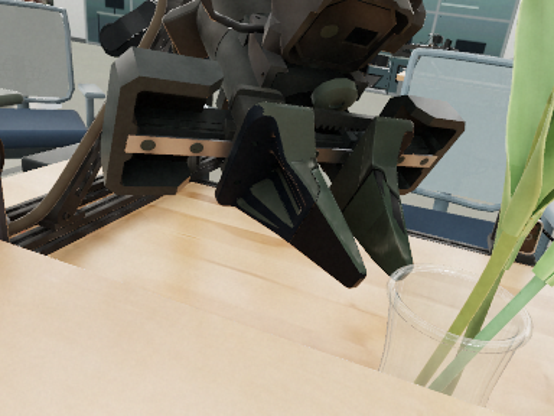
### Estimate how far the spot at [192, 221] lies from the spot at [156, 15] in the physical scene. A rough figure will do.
9 in.

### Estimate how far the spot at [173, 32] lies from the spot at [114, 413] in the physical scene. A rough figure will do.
10 in.

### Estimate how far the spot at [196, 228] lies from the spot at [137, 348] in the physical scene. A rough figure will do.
15 in.

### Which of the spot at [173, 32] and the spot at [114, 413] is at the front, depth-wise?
The spot at [114, 413].

